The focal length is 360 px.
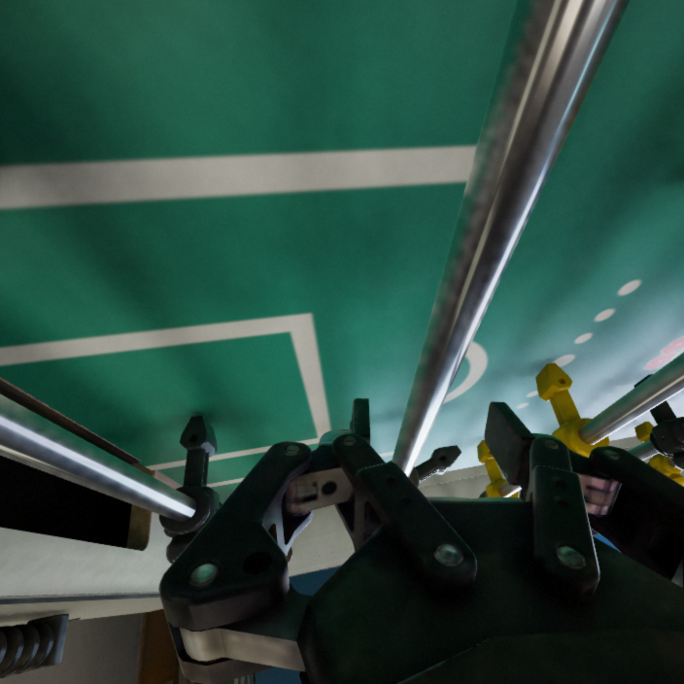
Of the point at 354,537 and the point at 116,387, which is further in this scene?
the point at 116,387

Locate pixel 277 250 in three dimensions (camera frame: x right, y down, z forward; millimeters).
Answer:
(-28, -39, 181)

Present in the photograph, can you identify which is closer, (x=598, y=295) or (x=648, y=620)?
(x=648, y=620)

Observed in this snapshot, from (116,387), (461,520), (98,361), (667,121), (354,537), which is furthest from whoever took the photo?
(116,387)

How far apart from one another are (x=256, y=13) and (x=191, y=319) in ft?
0.44

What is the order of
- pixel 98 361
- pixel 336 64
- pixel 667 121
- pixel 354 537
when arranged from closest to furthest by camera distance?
1. pixel 354 537
2. pixel 336 64
3. pixel 667 121
4. pixel 98 361

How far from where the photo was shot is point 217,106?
135mm

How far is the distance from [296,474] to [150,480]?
0.12m

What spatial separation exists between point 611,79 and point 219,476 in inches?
17.64

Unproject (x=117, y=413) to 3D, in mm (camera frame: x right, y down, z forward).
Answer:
(-159, 58, 275)

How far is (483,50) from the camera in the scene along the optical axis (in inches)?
5.05

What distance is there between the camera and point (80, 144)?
0.14 metres

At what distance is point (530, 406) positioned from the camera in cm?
38.9

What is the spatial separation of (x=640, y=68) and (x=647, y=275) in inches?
5.73

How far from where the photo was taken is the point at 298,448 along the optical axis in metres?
0.11

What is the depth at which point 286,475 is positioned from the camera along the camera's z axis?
101 mm

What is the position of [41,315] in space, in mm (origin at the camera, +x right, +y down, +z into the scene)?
(-141, -8, 195)

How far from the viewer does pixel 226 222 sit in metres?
0.17

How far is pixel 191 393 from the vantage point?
0.877ft

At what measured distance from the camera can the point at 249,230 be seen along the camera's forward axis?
0.562ft

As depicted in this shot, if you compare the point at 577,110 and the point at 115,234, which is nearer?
the point at 577,110

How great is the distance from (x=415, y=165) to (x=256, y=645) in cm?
16.5

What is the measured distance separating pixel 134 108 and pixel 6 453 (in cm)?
11.7
